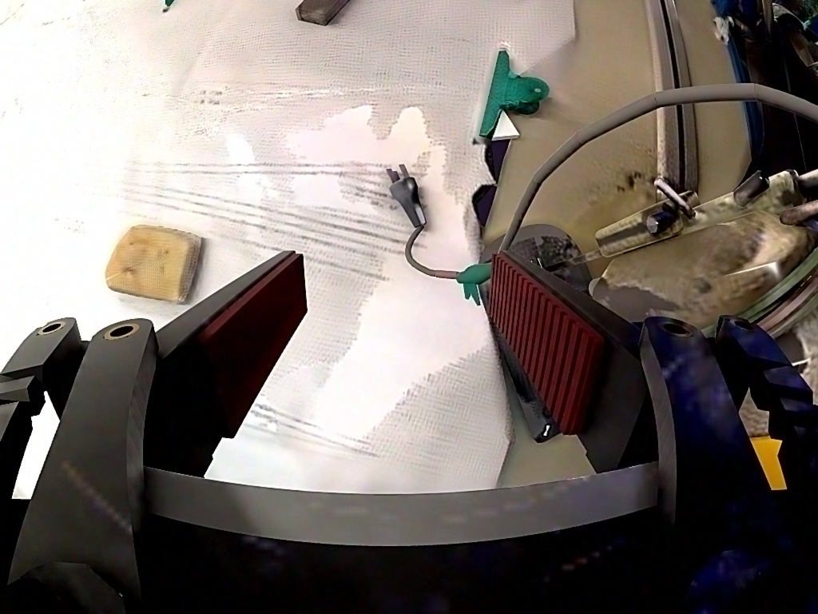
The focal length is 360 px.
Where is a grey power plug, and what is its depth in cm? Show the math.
Location: (410, 196)
Edges: (399, 177), (416, 227)
Span in pixels = √((416 - 399)² + (227 - 177)²) = 53 px
Actual span ≈ 5.1 cm
Distance from the camera = focal length · actual span / span in pixels = 360 · 5.1 / 53 = 34.6 cm
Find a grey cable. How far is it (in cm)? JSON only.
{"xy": [627, 113], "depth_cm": 9.8}
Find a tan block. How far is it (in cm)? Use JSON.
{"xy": [148, 252], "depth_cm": 32.6}
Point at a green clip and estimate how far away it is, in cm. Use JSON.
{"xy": [514, 95], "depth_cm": 34.7}
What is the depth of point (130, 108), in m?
0.35
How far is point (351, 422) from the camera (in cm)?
34.5
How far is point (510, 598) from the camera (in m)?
0.02
